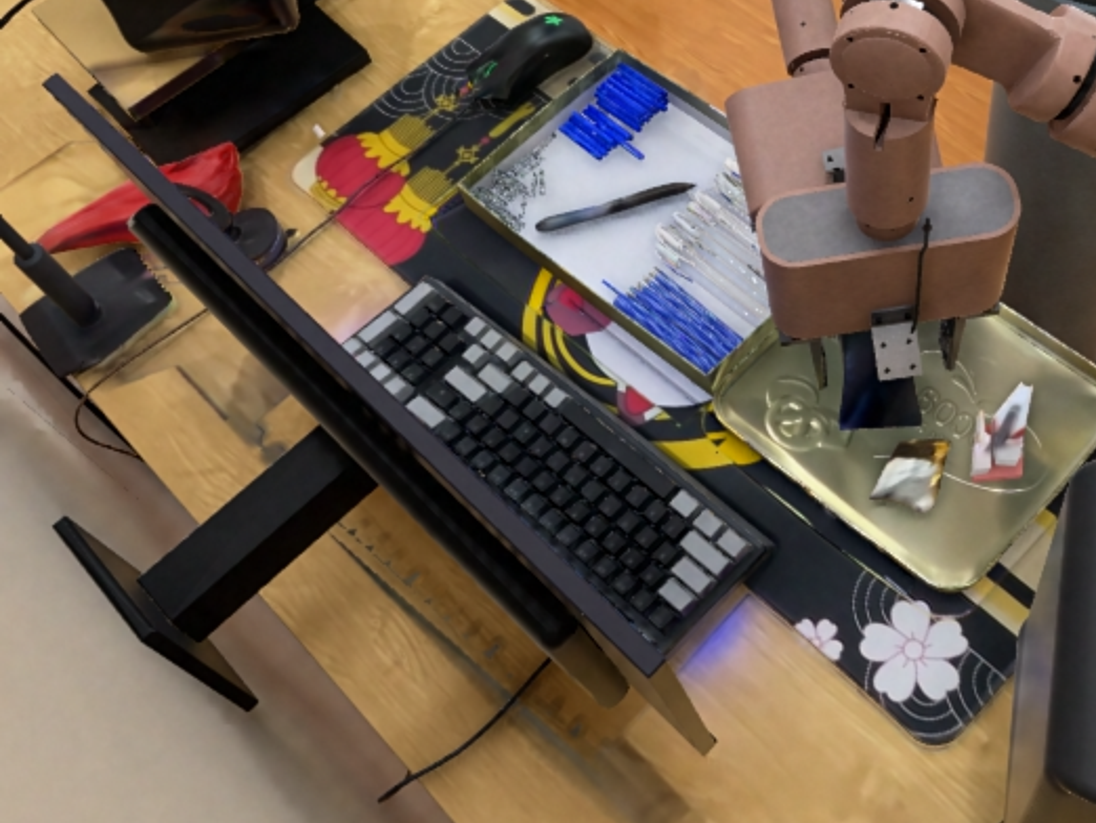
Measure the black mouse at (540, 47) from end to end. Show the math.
Physical size ≈ 12.6 cm
Endpoints: (472, 94), (579, 21)
Size in the image = sqrt((579 - 472)^2 + (94 - 21)^2) = 130 px
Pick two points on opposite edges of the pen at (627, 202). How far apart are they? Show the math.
Physical size ≈ 14.3 cm
Endpoints: (535, 228), (692, 184)
Size in the image = sqrt((692 - 535)^2 + (228 - 184)^2) = 163 px
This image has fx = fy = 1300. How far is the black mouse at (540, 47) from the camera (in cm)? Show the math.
Distance = focal length * physical size / size in the image = 1300 * 12.6 / 130 = 126.0 cm
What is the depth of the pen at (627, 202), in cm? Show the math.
Distance = focal length * physical size / size in the image = 1300 * 14.3 / 163 = 114.0 cm
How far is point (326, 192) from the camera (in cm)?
121.2
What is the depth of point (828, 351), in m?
1.05
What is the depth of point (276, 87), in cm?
127.1
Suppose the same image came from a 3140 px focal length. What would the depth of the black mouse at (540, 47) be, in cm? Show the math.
Distance = focal length * physical size / size in the image = 3140 * 12.6 / 130 = 304.3 cm
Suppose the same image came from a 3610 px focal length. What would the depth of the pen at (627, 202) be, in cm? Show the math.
Distance = focal length * physical size / size in the image = 3610 * 14.3 / 163 = 316.7 cm
